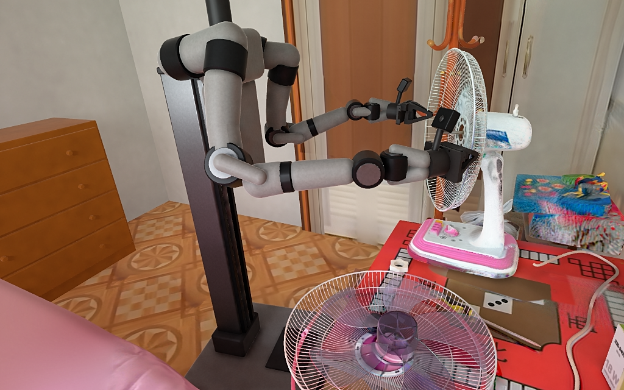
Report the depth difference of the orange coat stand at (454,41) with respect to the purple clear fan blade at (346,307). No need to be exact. It's 50 cm deeper.
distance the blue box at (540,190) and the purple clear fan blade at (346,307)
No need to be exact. Around 85 cm.
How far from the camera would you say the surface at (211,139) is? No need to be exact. Roughly 73 cm from the viewpoint.
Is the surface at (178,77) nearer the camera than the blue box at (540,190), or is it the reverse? The surface at (178,77) is nearer the lens.
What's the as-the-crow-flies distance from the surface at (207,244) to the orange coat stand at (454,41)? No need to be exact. Looks like 118 cm.
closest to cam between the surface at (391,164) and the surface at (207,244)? The surface at (391,164).
